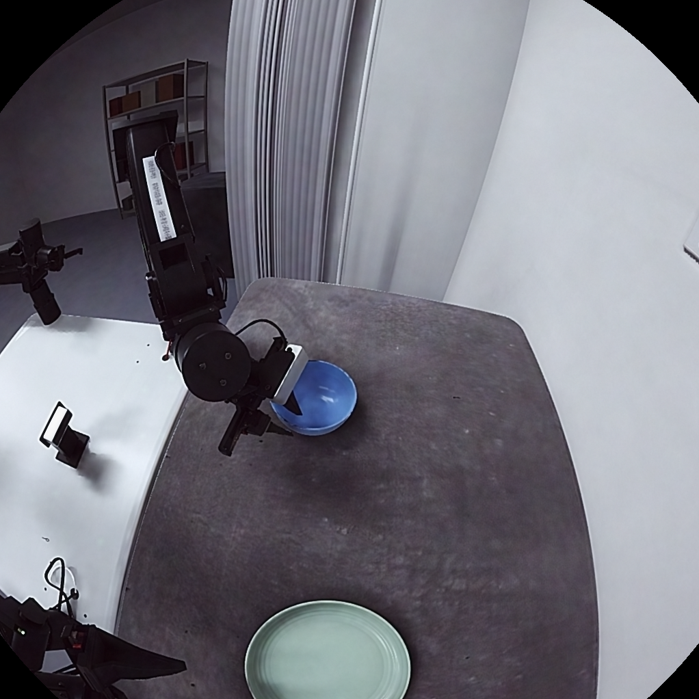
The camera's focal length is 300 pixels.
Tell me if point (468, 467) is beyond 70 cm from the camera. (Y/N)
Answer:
N
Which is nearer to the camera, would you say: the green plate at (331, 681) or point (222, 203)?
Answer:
The green plate at (331, 681)
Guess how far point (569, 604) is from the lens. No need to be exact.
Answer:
Approx. 27 cm
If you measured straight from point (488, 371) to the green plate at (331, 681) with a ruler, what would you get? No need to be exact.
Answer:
Approx. 64 cm
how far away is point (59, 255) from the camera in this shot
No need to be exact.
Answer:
Approx. 44 cm
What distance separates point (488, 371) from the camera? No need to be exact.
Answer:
Approx. 62 cm
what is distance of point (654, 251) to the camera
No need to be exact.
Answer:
Approx. 31 cm
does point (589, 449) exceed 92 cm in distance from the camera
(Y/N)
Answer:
N
